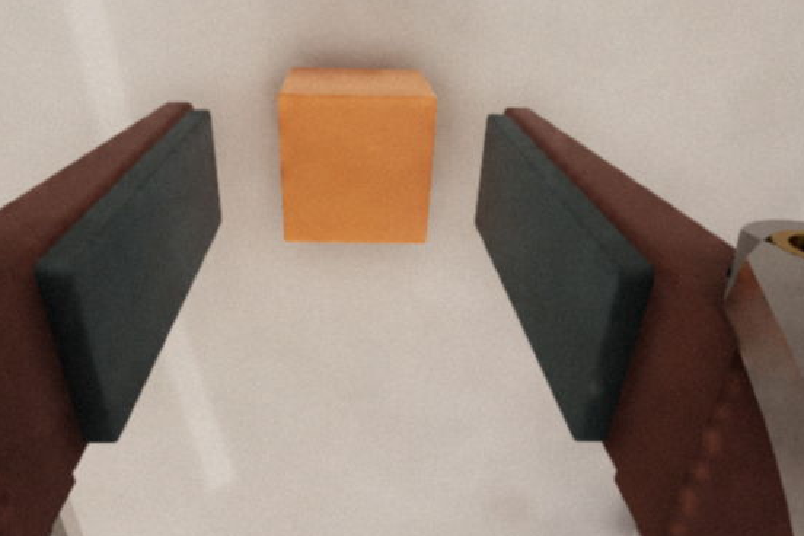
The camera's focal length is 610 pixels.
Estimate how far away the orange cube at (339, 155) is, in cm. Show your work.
True span ≈ 2.7 cm
Edge pixels: (279, 155), (432, 155)
Span in pixels = 432 − 279 = 153 px
Distance = focal length × true span ÷ span in pixels = 610 × 2.7 ÷ 153 = 10.8 cm
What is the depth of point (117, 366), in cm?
6.0
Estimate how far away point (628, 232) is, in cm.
5.7
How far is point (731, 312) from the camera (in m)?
0.040
